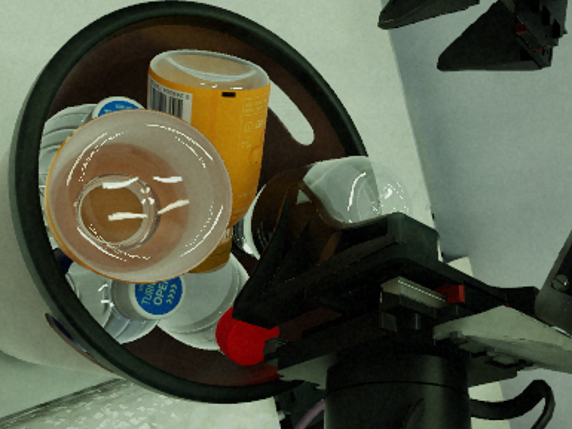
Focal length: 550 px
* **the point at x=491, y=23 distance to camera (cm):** 41.1
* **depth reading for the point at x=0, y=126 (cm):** 46.2
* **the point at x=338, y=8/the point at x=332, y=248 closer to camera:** point at x=332, y=248
